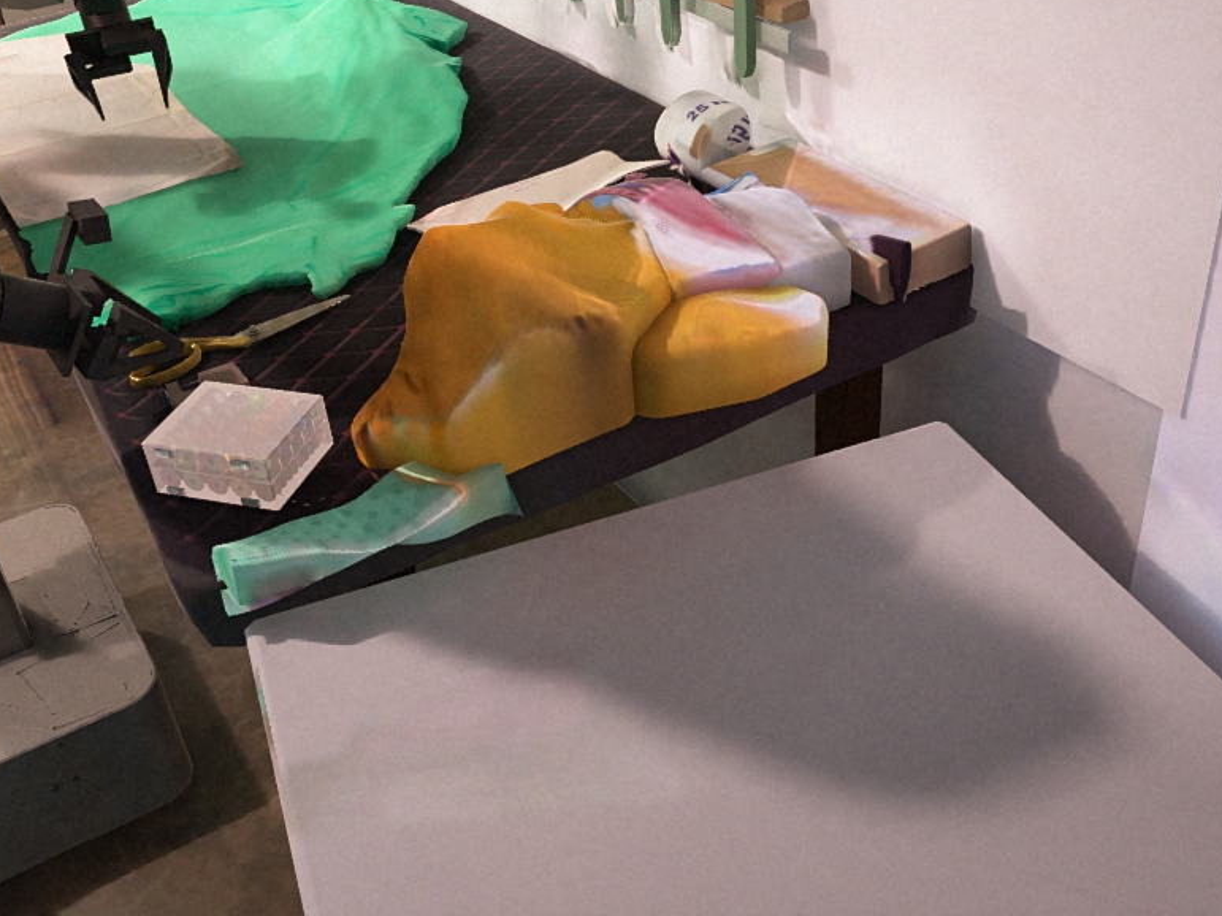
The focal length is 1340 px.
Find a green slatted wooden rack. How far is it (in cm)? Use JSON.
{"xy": [763, 34], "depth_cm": 146.0}
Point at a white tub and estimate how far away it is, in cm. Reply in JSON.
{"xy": [698, 138], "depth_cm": 150.0}
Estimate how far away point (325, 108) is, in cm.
185.2
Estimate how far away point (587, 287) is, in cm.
115.2
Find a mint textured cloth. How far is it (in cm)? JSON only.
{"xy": [284, 550], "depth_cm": 101.9}
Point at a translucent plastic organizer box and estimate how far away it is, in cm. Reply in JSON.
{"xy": [255, 450], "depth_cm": 109.1}
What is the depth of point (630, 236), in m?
1.224
